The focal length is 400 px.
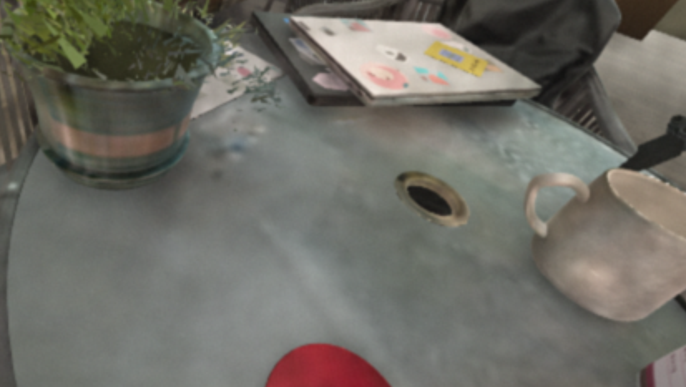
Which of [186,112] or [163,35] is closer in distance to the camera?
[186,112]

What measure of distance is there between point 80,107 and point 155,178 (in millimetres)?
96

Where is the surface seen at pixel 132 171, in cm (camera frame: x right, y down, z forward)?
(-17.1, -1.7, 28.9)

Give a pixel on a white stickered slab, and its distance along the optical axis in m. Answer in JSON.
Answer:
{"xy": [361, 50], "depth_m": 0.557}

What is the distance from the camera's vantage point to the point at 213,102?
432 mm

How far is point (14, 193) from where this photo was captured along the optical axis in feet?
0.826

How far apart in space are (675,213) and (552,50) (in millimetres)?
539

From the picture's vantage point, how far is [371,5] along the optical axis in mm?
939

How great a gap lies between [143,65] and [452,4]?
2.441ft

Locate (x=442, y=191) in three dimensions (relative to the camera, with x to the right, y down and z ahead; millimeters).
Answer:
(90, -7, 474)

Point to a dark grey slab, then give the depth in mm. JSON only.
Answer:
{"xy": [299, 68], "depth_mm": 509}

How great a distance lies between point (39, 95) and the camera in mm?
227

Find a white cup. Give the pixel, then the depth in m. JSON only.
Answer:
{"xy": [592, 251], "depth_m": 0.391}

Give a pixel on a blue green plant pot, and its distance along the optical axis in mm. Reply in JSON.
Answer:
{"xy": [117, 67], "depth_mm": 260}

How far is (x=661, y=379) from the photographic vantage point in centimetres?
35.3

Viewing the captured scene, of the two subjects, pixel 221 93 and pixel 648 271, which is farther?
pixel 221 93

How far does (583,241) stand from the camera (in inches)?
15.52

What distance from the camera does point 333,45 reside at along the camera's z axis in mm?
539

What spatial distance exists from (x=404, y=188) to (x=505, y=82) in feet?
0.943

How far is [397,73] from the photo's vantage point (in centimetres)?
53.5
